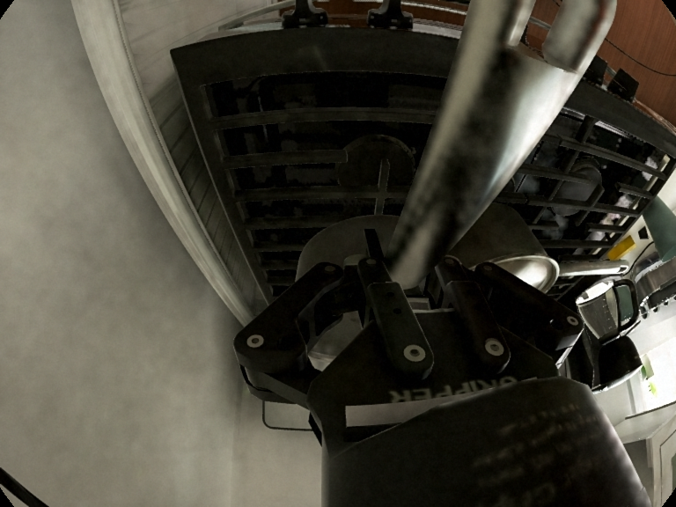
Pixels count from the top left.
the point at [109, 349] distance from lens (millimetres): 228
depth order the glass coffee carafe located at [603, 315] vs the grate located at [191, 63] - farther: glass coffee carafe
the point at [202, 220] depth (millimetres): 469
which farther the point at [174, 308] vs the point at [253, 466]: point at [253, 466]
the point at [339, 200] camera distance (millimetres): 419
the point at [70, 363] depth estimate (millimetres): 167
